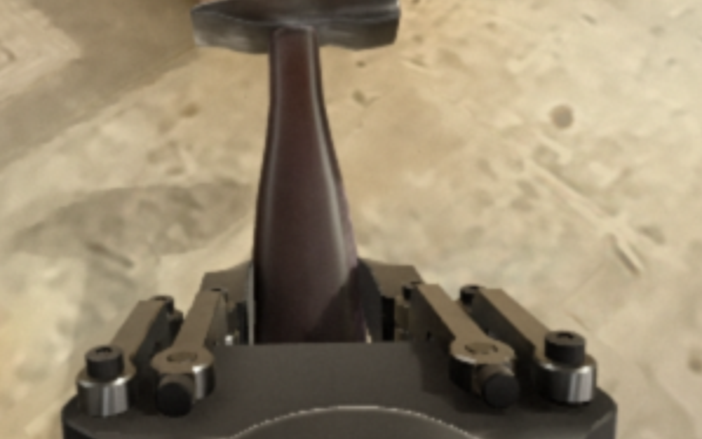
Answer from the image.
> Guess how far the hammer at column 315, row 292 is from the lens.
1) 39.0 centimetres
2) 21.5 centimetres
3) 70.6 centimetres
2
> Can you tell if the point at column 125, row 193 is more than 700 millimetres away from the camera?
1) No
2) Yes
1
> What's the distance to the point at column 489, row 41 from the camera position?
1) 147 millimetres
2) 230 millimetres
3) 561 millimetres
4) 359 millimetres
4
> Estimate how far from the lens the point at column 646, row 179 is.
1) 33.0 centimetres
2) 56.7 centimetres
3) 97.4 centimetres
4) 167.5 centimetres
1
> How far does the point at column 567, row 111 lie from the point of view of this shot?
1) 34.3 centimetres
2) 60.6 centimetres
1
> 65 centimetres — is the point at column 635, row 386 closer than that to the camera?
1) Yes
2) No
1
